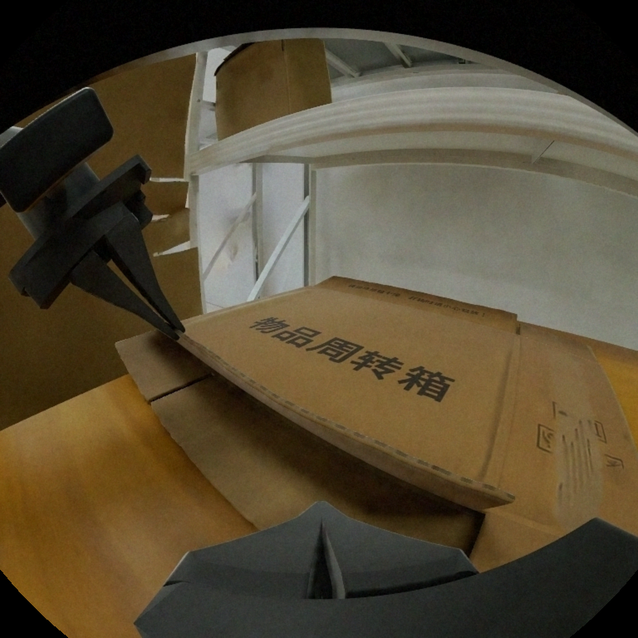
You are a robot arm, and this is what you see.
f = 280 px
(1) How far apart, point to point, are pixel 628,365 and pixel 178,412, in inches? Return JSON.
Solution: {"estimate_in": 20.5}
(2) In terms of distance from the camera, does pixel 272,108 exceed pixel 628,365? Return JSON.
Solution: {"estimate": true}
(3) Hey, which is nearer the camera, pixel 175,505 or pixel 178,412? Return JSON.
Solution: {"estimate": "pixel 175,505"}
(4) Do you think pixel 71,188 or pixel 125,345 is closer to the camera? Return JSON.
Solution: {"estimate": "pixel 71,188"}
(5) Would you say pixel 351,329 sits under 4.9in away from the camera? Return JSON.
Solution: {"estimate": false}
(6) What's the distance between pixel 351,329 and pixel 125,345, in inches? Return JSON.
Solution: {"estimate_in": 9.7}
